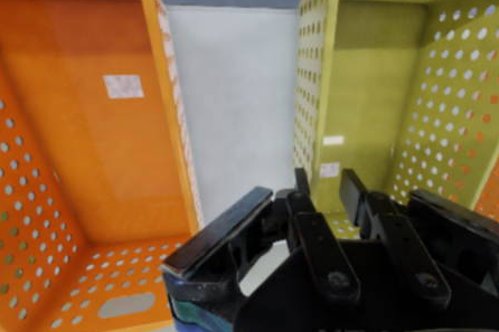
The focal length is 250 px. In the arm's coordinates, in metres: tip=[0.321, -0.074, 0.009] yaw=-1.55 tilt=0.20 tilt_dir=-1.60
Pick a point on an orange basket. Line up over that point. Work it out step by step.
Orange basket: at (69, 56)
Going straight down, the gripper lands at: (314, 171)
Error right in the picture ~ -0.189 m
Error up in the picture ~ 0.076 m
Picture right, in the arm's axes = (cos(yaw), sin(yaw)) = (cos(-1.55), sin(-1.55)) = (0.021, -1.000)
Picture up, in the arm's axes = (-sin(yaw), cos(yaw)) = (1.000, 0.021)
Move = error right * picture right + error up * picture up = -0.189 * (0.021, -1.000) + 0.076 * (1.000, 0.021) = (0.072, 0.191) m
Goal = tip + move = (0.321, -0.074) + (0.072, 0.191) = (0.393, 0.117) m
Length of the move = sqrt(0.072**2 + 0.191**2) = 0.204 m
Lined up to begin with (within 0.02 m)? 0.204 >= 0.02, so no
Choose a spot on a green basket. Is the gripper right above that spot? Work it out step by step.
Green basket: at (341, 79)
Going straight down, the gripper lands at: (314, 171)
Error right in the picture ~ 0.064 m
Error up in the picture ~ 0.057 m
Picture right, in the arm's axes = (cos(yaw), sin(yaw)) = (cos(-1.55), sin(-1.55)) = (0.021, -1.000)
Picture up, in the arm's axes = (-sin(yaw), cos(yaw)) = (1.000, 0.021)
Move = error right * picture right + error up * picture up = 0.064 * (0.021, -1.000) + 0.057 * (1.000, 0.021) = (0.058, -0.063) m
Goal = tip + move = (0.321, -0.074) + (0.058, -0.063) = (0.379, -0.137) m
Length of the move = sqrt(0.058**2 + (-0.063)**2) = 0.086 m
Lined up (within 0.02 m)? 0.086 >= 0.02, so no
